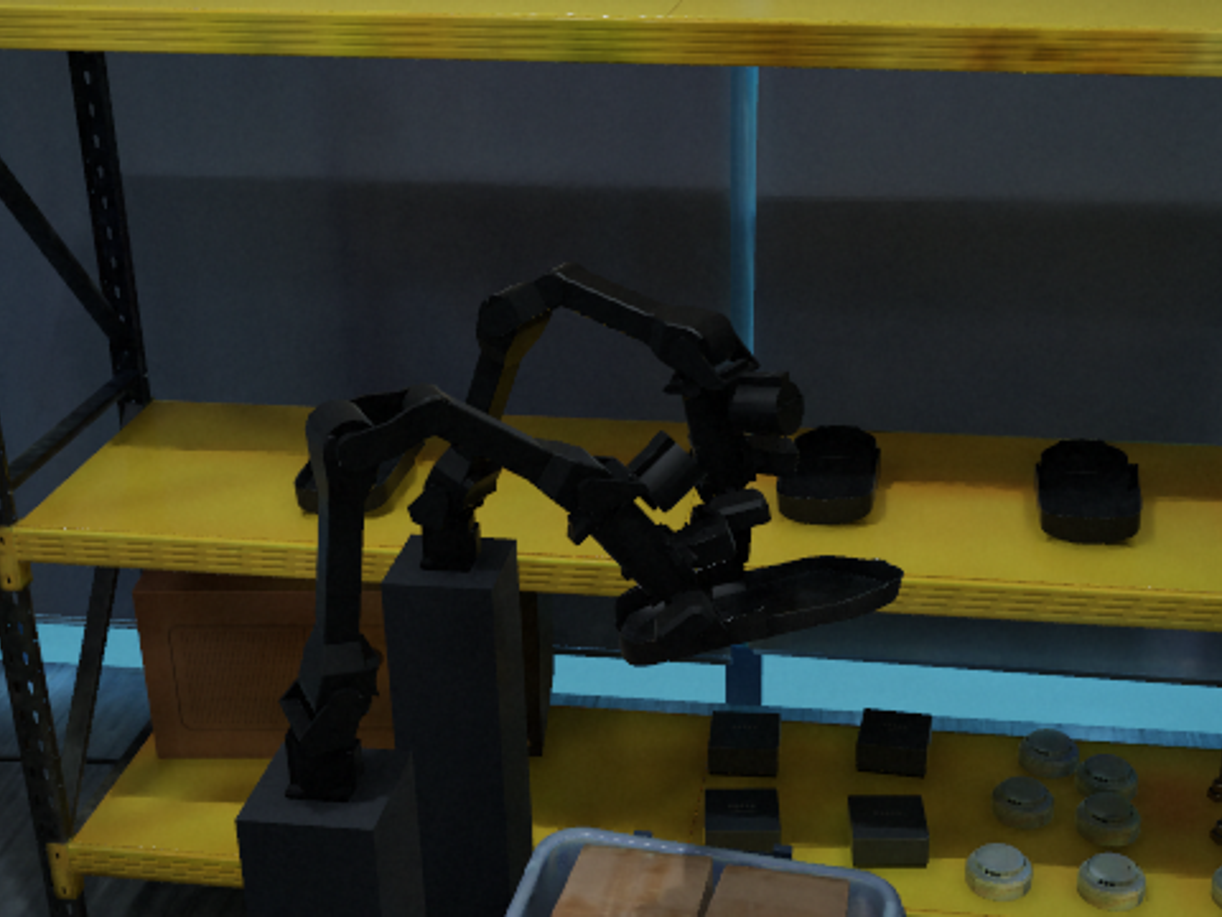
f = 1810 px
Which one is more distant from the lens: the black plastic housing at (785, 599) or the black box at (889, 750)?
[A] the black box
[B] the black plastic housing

A

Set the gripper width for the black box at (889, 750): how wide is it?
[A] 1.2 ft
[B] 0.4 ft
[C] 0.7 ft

B

